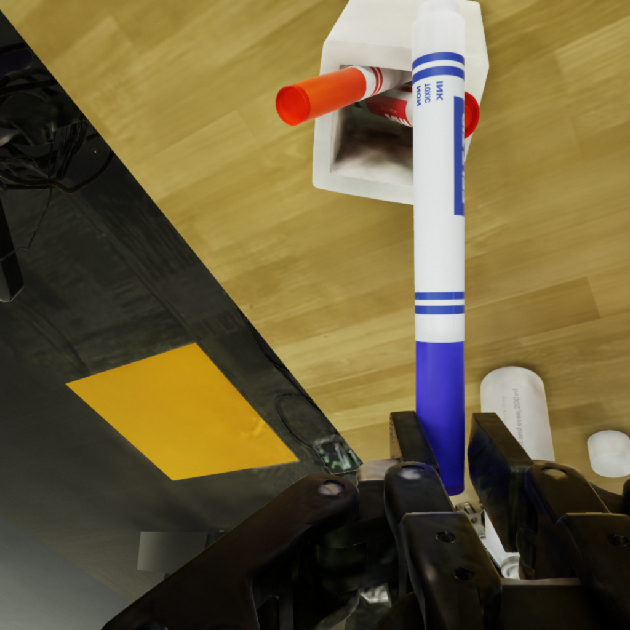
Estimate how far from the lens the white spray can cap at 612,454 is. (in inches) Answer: ~18 in
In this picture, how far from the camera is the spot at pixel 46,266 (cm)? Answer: ~157 cm
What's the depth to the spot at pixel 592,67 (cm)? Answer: ~29 cm
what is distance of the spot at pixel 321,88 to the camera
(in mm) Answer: ~200 mm
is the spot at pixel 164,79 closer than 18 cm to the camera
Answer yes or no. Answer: No
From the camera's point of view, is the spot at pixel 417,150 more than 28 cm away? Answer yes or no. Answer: No
